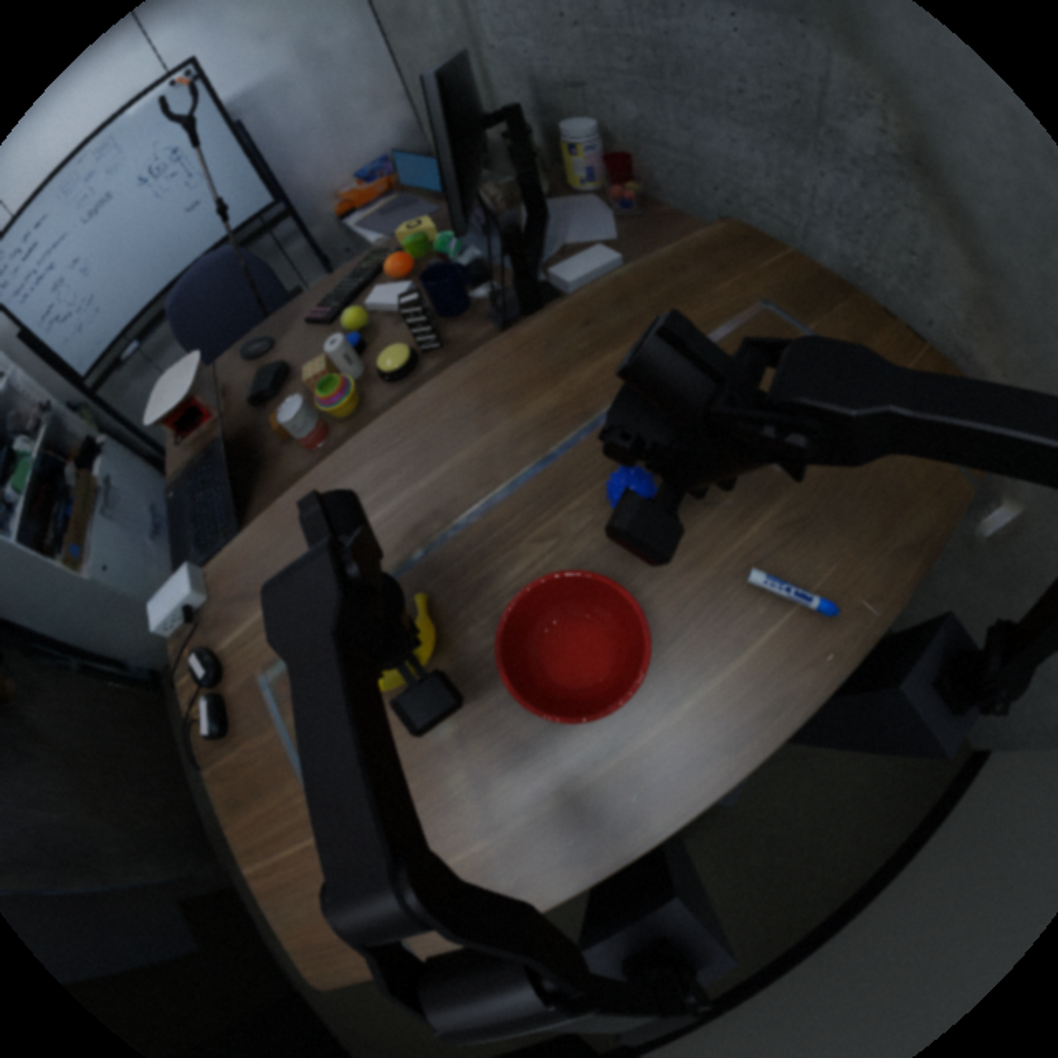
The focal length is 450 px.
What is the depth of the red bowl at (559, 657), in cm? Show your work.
Physical size ≈ 16.3 cm
Opposite edges: (494, 647), (650, 647)
Size in pixels = 650 - 494 = 156 px
Depth = focal length * physical size / size in pixels = 450 * 16.3 / 156 = 47.0 cm
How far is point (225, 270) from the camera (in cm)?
119.9
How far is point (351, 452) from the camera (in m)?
0.693
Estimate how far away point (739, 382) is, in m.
0.242
